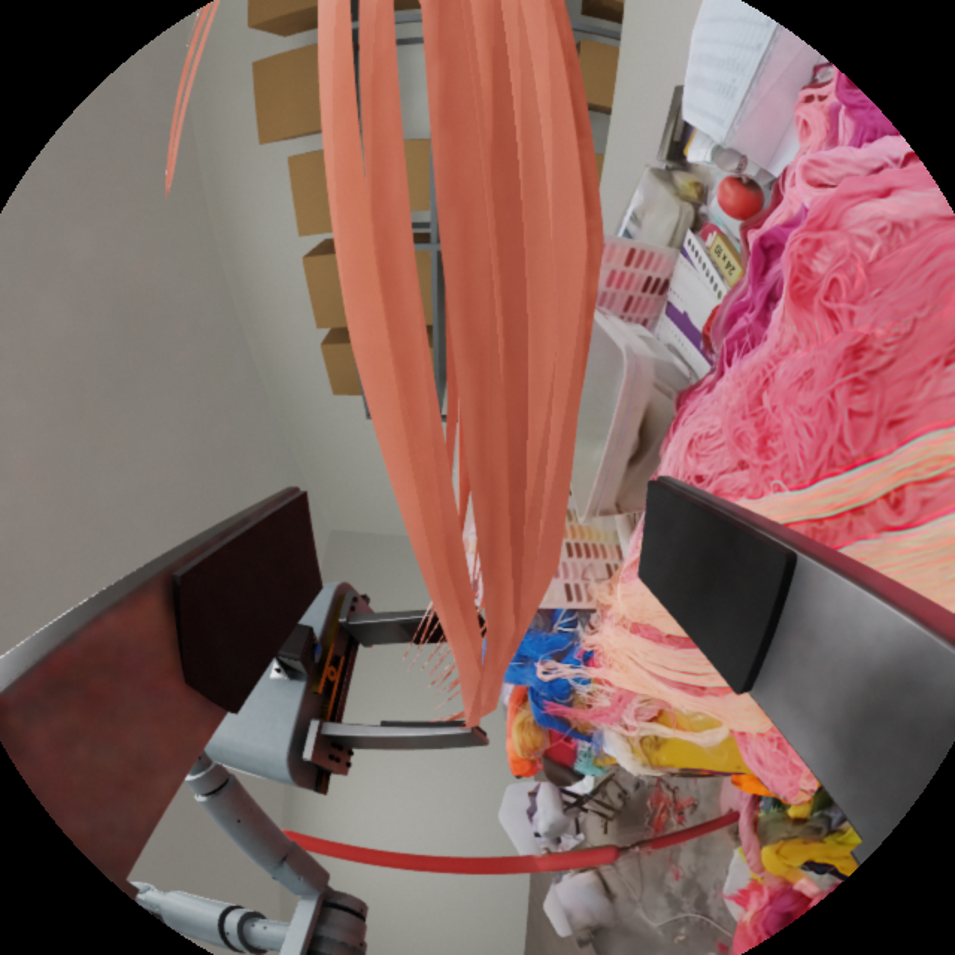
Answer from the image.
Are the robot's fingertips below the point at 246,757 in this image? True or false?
false
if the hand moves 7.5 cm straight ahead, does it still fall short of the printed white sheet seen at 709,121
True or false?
true
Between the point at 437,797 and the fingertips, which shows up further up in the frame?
the fingertips
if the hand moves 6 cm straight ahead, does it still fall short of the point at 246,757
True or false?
false
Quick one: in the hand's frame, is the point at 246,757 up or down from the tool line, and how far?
down 15.9 cm
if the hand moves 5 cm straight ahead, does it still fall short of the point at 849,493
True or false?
false
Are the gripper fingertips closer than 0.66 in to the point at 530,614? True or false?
false
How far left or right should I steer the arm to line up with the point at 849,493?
right 18.0 cm
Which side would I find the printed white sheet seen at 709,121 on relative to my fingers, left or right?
right
